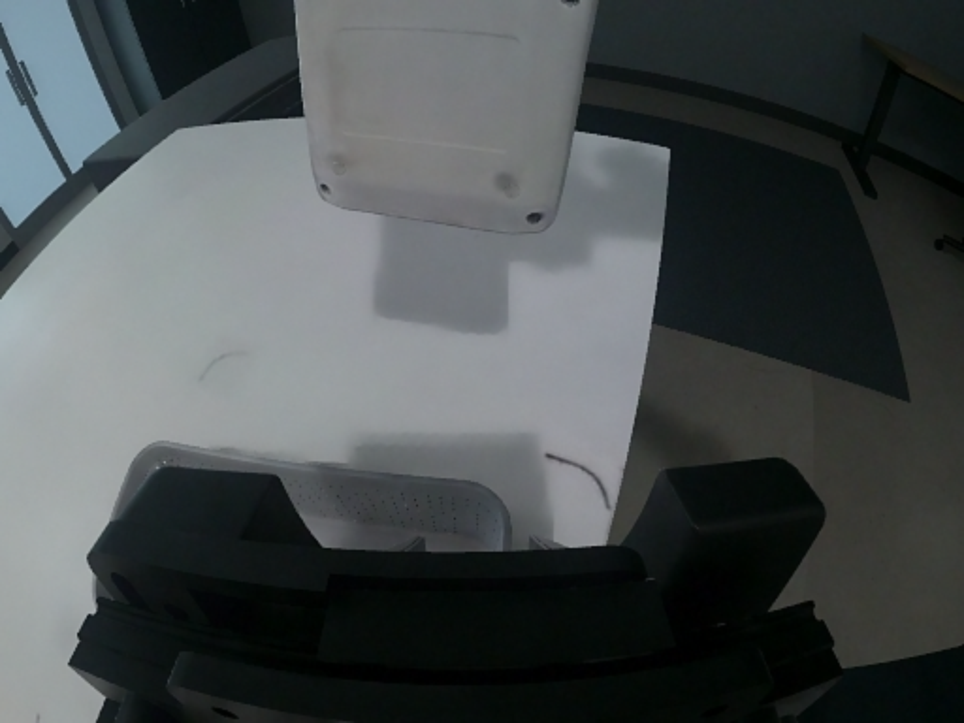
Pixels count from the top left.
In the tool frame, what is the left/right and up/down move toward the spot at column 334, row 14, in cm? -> You'd move 3.9 centimetres to the left and 16.7 centimetres up.
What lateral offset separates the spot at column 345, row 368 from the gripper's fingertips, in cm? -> Looks like 8.2 centimetres to the left.
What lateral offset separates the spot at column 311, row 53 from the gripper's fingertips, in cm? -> Looks like 4.8 centimetres to the left.
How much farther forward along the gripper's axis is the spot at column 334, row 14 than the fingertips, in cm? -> It's 2.8 centimetres.
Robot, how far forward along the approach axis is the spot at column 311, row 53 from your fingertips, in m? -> Roughly 0.036 metres ahead of the tips.
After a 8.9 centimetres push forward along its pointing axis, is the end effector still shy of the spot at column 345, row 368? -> Yes
